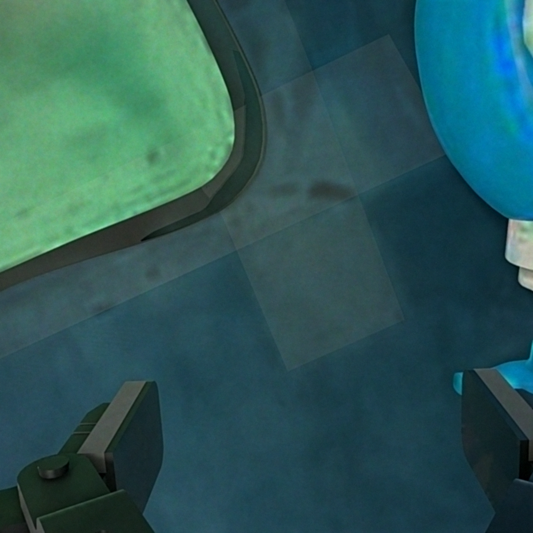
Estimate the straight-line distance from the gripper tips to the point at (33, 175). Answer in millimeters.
approx. 147 millimeters
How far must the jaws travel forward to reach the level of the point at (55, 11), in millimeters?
approx. 96 millimeters
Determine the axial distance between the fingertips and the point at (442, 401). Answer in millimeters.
approx. 98 millimeters
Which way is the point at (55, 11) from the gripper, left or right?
left
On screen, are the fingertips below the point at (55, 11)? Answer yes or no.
yes
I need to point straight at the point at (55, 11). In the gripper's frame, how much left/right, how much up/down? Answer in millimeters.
left: 90 millimeters / up: 108 millimeters
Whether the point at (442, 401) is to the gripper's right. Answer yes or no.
yes
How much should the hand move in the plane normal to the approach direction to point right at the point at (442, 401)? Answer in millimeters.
right: 57 millimeters / down: 41 millimeters
